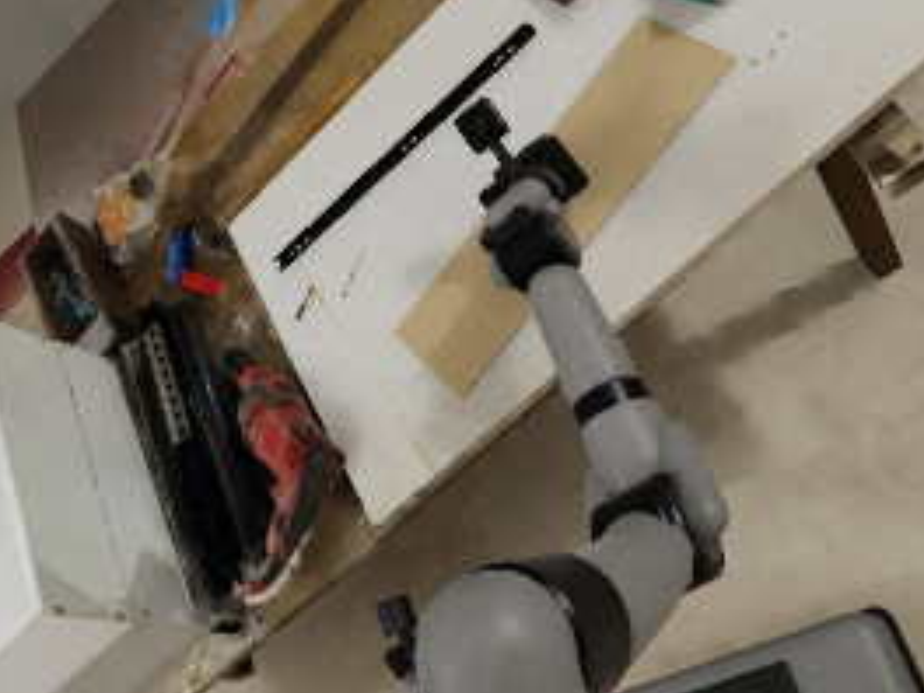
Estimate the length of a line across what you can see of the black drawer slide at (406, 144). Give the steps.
Real span ≈ 43.9 cm
Edge pixels: (280, 264), (531, 27)
Span in the image = √((531 − 280)² + (264 − 27)²) = 345 px
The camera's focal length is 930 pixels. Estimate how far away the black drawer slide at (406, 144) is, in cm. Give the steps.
Depth = focal length × real span ÷ span in the image = 930 × 43.9 ÷ 345 = 118.3 cm
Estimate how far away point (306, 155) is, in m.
1.286
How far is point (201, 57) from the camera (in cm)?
188.9
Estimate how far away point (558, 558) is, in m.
0.516
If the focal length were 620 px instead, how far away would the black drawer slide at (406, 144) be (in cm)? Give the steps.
Depth = focal length × real span ÷ span in the image = 620 × 43.9 ÷ 345 = 78.9 cm
